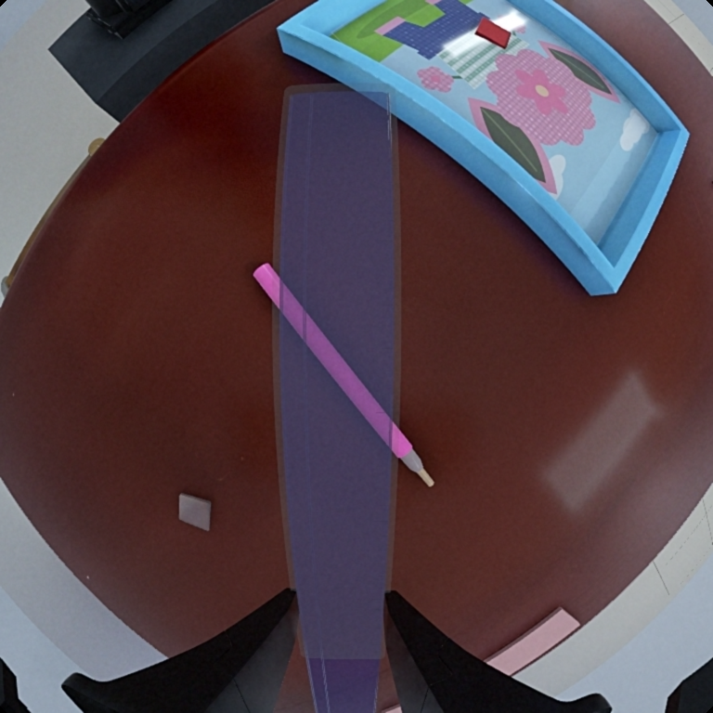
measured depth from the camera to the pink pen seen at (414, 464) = 13 cm
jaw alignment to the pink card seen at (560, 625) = 13 cm right, 9 cm down
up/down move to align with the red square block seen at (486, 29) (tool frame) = 24 cm up
